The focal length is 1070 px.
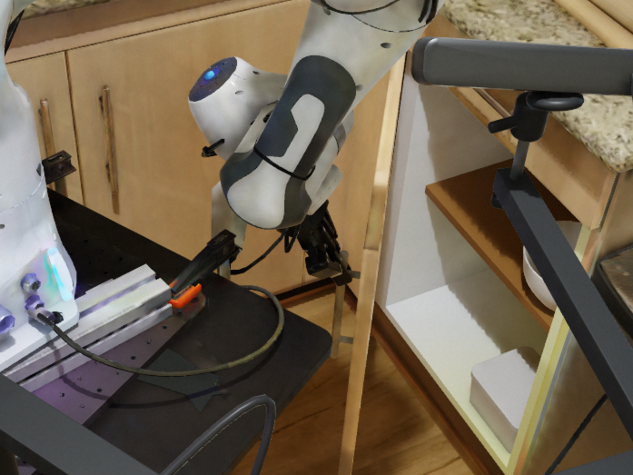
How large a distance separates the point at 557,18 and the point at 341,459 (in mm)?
707

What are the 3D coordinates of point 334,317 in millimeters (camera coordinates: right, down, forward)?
(25, 108, 1445)

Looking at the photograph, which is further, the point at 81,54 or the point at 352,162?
the point at 352,162

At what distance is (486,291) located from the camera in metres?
2.066

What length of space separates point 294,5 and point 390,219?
45.3 cm

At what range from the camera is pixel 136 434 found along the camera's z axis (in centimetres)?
102.2

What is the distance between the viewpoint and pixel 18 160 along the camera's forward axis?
0.926 meters

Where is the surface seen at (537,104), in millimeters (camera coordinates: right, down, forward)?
(137, -83, 664)

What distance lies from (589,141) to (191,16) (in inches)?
24.32

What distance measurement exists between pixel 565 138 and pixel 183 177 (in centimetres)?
66.6

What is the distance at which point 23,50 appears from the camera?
1.444 m

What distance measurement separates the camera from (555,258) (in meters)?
0.681

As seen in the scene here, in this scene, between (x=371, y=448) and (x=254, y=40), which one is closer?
(x=254, y=40)

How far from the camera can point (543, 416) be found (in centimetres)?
163.0

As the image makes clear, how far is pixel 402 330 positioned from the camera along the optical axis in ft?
6.500

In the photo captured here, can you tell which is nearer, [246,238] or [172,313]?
[172,313]

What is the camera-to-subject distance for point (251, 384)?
1.075 metres
